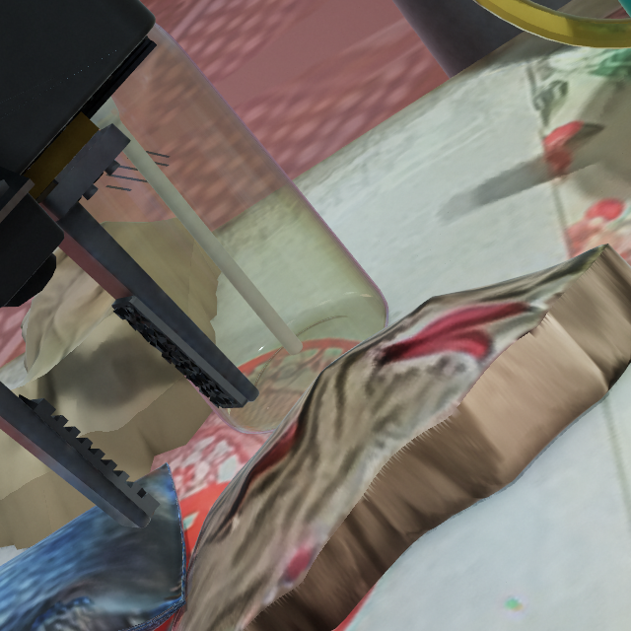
Depth of the crumpled brown towel @ [432, 421] from the viewer?
=> 0.830 metres
Depth of the spot at [335, 560] from the viewer?
=> 0.833 metres
Depth of the spot at [625, 274] from the viewer?
=> 0.859 metres
Depth of the spot at [529, 433] from the viewer?
=> 0.833 metres
Depth of the spot at [26, 609] from the viewer?
=> 0.899 metres
